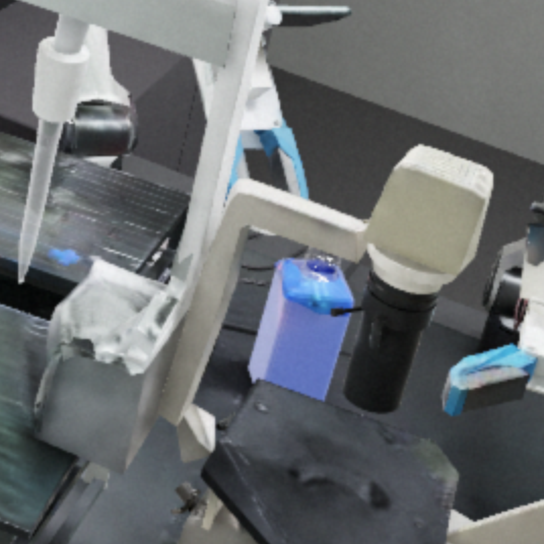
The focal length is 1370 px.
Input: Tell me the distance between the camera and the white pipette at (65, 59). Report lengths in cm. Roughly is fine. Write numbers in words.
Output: Ninety-nine centimetres.
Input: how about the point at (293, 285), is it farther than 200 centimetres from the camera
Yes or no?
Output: No.
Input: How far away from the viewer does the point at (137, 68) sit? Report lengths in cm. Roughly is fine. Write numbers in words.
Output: Two hundred twenty-eight centimetres.
